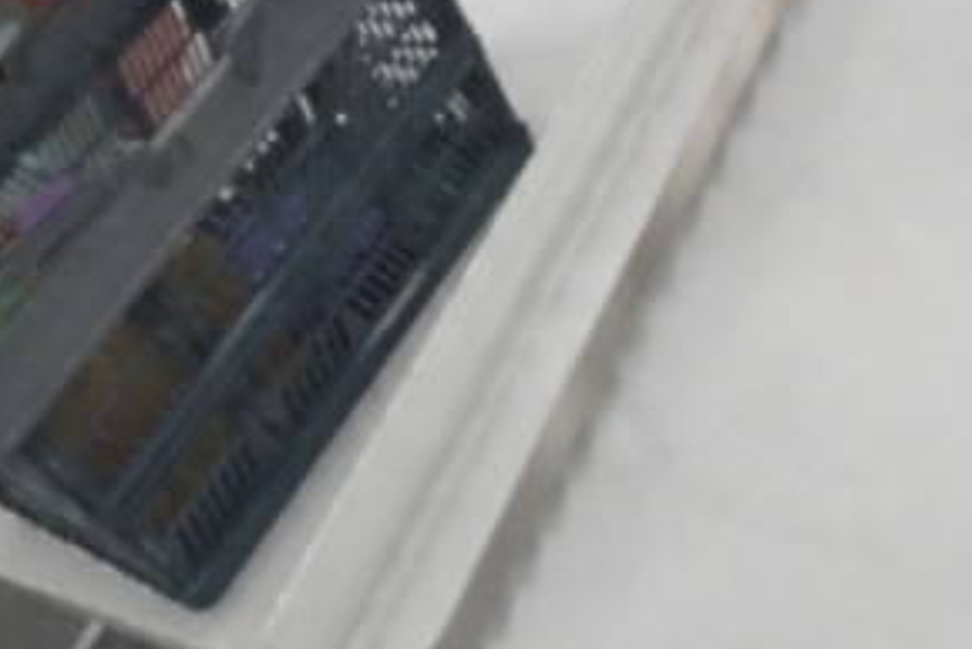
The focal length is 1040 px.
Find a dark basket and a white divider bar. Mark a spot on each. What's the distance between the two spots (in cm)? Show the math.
Dark basket: pixel (28, 354), depth ≈ 36.8 cm
White divider bar: pixel (398, 469), depth ≈ 41.7 cm
Gap in the image plane ≈ 13.6 cm
Depth gap = 41.7 - 36.8 = 4.9 cm
Total distance = sqrt(gap in the image plane^2 + depth gap^2) = sqrt(13.6^2 + 4.9^2) = 14.5 cm
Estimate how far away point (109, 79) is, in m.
0.568
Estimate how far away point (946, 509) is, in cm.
37.2
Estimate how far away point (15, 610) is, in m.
1.827
